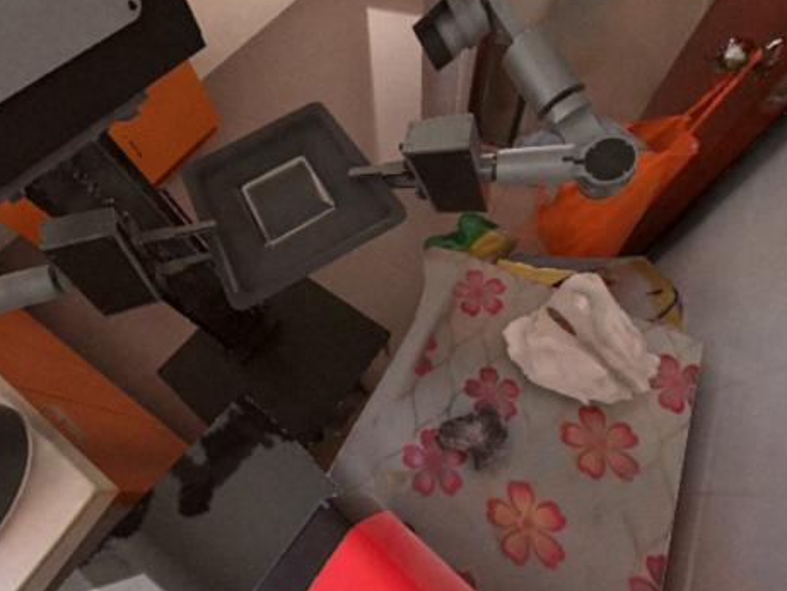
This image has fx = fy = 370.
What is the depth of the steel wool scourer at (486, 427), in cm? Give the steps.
True span ≈ 8.1 cm
Edges: (458, 450), (505, 413)
Span in pixels = √((505 − 458)² + (450 − 413)²) = 60 px
Depth = focal length × true span ÷ span in pixels = 370 × 8.1 ÷ 60 = 50.0 cm
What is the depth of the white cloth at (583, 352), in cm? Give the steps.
True span ≈ 15.7 cm
Edges: (539, 384), (629, 319)
Span in pixels = √((629 − 539)² + (384 − 319)²) = 111 px
Depth = focal length × true span ÷ span in pixels = 370 × 15.7 ÷ 111 = 52.3 cm
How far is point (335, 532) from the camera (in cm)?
22.4
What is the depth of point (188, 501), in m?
0.470
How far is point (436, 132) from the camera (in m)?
0.416
